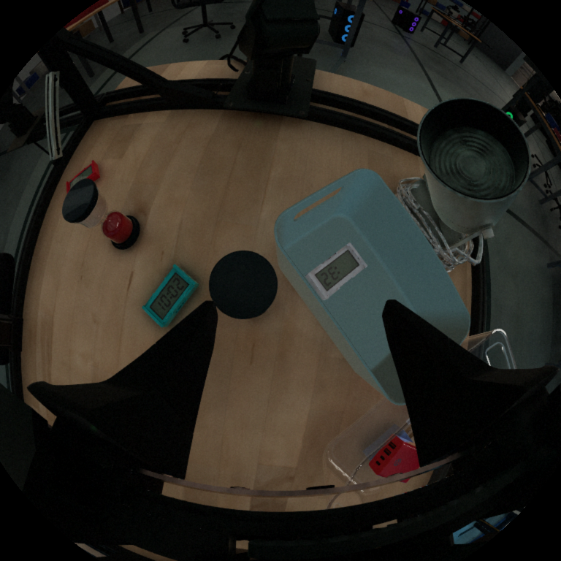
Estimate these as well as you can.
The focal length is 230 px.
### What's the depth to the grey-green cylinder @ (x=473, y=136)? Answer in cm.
14.2

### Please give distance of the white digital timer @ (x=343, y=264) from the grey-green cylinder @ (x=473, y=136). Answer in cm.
21.0

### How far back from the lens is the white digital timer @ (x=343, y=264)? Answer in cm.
24.5

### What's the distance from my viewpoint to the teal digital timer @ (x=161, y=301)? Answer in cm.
22.7

